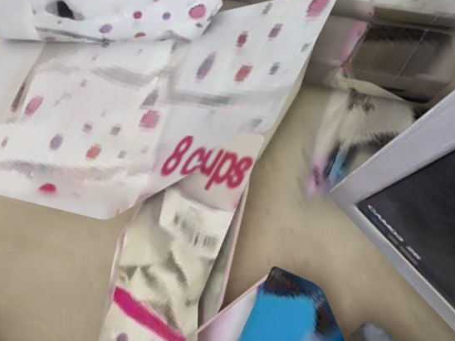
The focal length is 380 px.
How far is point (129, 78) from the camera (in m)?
0.26
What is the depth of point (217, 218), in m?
0.24
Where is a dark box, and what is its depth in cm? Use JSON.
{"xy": [403, 68], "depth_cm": 31.3}
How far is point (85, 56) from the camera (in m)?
0.26
